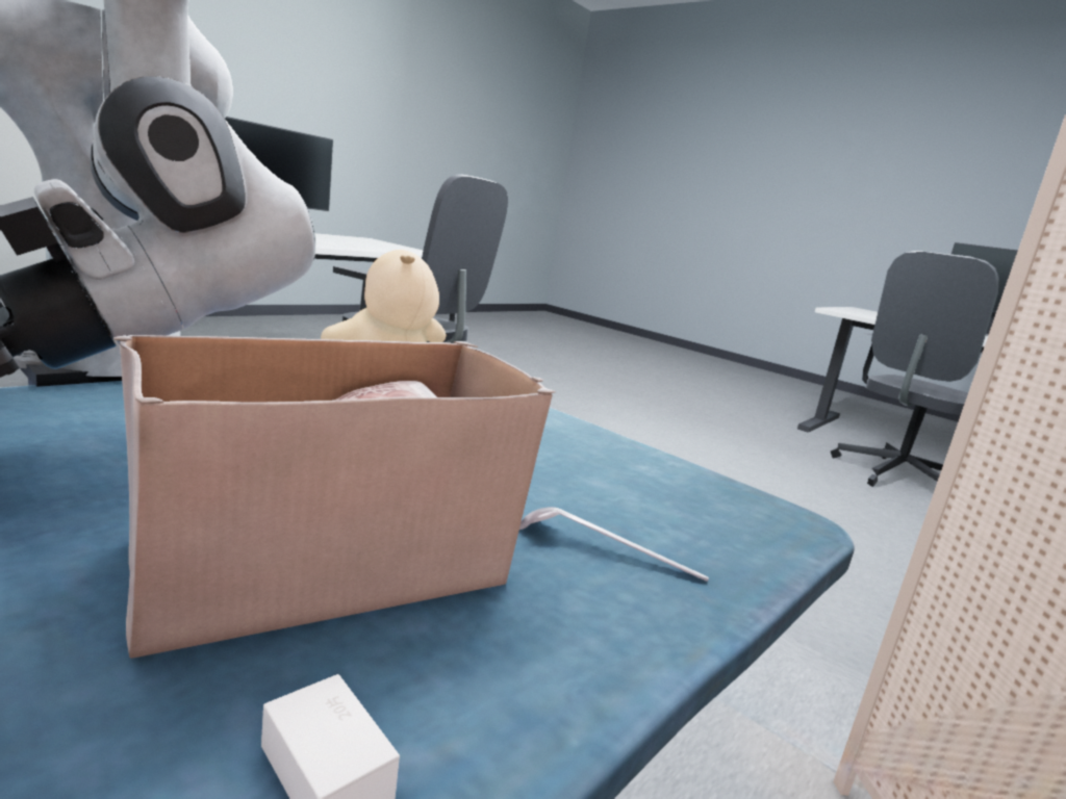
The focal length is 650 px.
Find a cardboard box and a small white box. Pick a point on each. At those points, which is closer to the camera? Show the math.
Cardboard box: pixel (426, 483), depth ≈ 39.5 cm
Small white box: pixel (328, 729), depth ≈ 28.6 cm
Depths: 28.6 < 39.5
Answer: small white box
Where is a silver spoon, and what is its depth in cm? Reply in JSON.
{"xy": [529, 520], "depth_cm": 53.1}
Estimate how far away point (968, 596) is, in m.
1.037
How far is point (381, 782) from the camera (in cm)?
27.5
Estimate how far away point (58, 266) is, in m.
0.467
